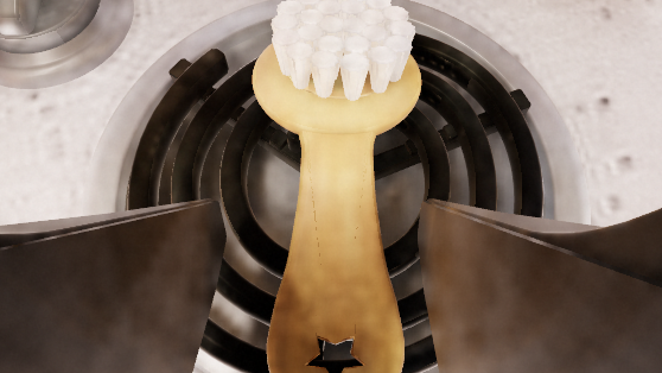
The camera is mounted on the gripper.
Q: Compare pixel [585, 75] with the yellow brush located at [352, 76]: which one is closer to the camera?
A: The yellow brush located at [352, 76]
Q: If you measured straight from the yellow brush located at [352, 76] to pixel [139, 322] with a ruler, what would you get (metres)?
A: 0.066 metres
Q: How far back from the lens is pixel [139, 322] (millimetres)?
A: 77 millimetres
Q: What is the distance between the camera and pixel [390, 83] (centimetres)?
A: 12.9 centimetres
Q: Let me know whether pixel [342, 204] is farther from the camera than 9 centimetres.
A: Yes
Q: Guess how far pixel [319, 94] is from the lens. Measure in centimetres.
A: 12.5 centimetres
